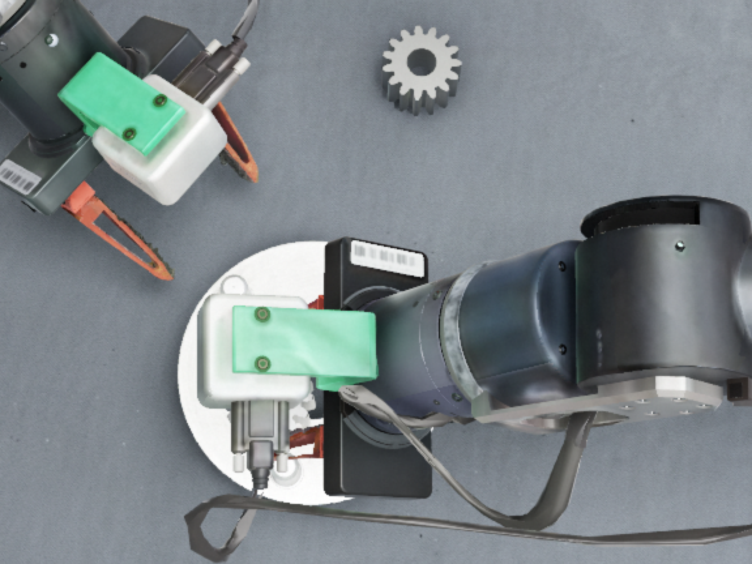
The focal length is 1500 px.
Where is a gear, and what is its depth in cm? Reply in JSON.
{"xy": [397, 58], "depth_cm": 79.0}
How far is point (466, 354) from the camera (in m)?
0.56
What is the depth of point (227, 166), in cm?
79.9
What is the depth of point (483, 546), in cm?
75.5
